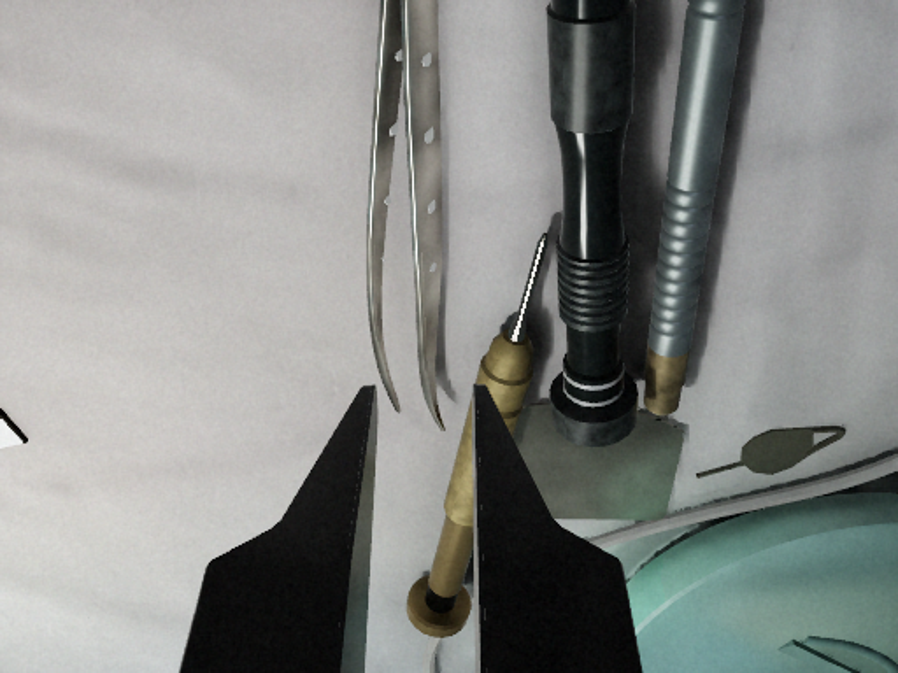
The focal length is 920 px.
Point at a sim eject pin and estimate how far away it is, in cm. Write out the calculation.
Pixel: (793, 446)
Edge pixels: (696, 476), (844, 427)
Span in the image = sqrt((844 - 696)**2 + (476 - 427)**2) = 156 px
Physical span ~ 3.3 cm
Distance from the camera = focal length * physical span / span in the image = 920 * 3.3 / 156 = 19.5 cm
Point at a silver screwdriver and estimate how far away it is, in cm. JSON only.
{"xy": [672, 288], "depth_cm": 16.4}
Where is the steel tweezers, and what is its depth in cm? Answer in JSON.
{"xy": [420, 28], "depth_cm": 13.4}
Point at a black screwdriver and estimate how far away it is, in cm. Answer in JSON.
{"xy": [598, 277], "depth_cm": 15.5}
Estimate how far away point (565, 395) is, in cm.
18.0
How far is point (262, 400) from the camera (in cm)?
19.4
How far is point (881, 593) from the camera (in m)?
0.216
